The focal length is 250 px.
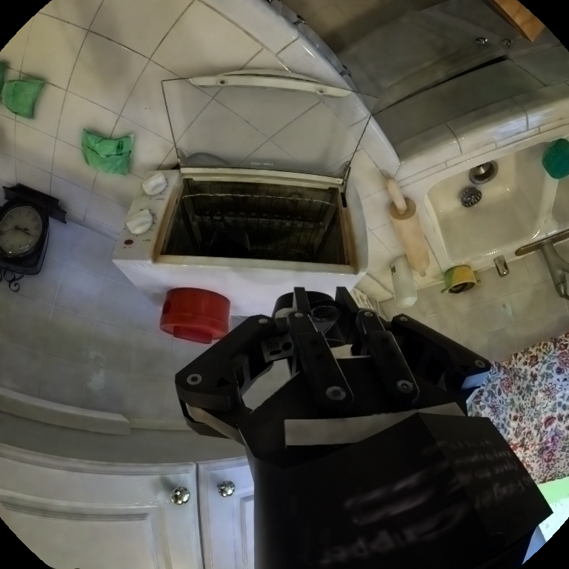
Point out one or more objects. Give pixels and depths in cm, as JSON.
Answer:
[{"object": "wooden rolling pin", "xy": [408, 235], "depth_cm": 48.9}, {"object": "red container", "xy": [178, 316], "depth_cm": 35.5}, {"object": "green packet", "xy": [116, 158], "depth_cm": 33.3}, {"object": "black clock", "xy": [22, 218], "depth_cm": 33.0}]

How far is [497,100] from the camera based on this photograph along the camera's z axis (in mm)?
262

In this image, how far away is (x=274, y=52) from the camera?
0.221 meters

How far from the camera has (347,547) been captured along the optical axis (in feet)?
0.077

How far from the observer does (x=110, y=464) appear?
214 millimetres

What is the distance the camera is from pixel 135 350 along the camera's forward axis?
0.546 meters

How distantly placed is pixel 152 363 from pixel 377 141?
2.271ft

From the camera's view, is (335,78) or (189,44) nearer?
(189,44)

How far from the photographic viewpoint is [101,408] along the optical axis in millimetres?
432

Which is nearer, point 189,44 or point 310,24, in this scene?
point 189,44

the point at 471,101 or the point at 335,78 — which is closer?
the point at 335,78

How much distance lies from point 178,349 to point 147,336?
0.309ft

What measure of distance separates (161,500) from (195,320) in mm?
283

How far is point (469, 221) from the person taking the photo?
2.281 feet

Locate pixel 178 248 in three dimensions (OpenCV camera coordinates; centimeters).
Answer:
(-17.7, -6.0, 39.4)

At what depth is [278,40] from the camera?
20.4 centimetres

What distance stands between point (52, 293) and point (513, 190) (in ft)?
4.515

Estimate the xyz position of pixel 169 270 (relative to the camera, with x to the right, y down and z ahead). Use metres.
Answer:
(-0.158, -0.020, 0.322)
